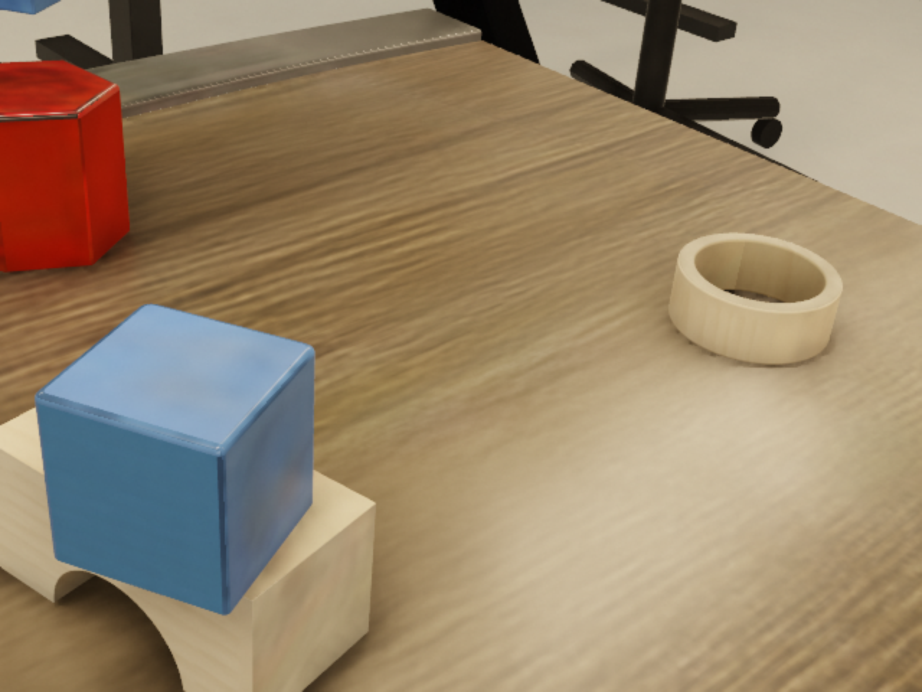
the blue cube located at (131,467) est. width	2 inches.
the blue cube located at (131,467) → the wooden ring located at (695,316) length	7 inches.
